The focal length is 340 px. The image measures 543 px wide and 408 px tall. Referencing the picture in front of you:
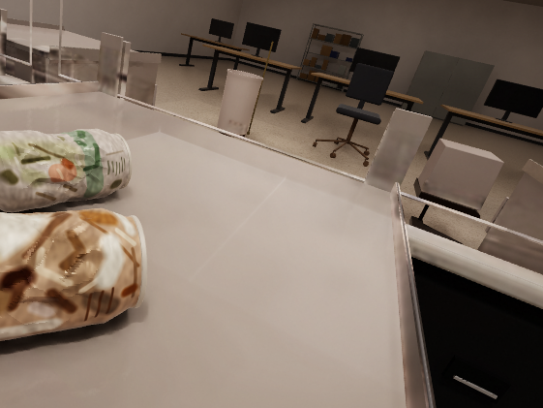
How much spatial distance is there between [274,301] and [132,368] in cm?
11.1

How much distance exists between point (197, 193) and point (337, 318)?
0.625ft

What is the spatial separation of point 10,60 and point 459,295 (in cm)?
130.0

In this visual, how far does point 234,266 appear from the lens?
0.278 metres

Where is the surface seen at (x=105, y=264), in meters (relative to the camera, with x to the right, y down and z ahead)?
(-0.085, 0.030, 0.164)

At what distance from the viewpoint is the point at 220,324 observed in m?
0.222

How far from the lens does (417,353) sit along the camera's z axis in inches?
9.17

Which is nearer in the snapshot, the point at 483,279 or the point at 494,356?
the point at 483,279

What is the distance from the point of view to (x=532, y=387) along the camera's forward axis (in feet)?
2.079

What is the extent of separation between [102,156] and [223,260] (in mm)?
136

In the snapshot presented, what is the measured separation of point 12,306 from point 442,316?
0.638 meters

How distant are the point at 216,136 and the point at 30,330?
466 millimetres

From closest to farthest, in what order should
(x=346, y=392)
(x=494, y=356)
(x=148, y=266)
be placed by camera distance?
(x=346, y=392) < (x=148, y=266) < (x=494, y=356)

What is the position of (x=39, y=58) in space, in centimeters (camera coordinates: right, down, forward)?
(-70.2, -43.5, 89.6)

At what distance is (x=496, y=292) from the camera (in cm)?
59.7

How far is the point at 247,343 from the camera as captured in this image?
21.7 centimetres

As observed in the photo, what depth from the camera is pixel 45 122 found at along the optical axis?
42.0 centimetres

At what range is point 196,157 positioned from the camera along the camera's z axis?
0.467m

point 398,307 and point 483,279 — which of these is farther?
point 483,279

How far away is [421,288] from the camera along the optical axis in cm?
62.7

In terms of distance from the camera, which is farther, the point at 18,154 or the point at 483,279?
the point at 483,279

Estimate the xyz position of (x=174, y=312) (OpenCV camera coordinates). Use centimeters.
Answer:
(-6.4, 6.8, 21.7)

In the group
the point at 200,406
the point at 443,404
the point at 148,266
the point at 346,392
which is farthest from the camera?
the point at 443,404
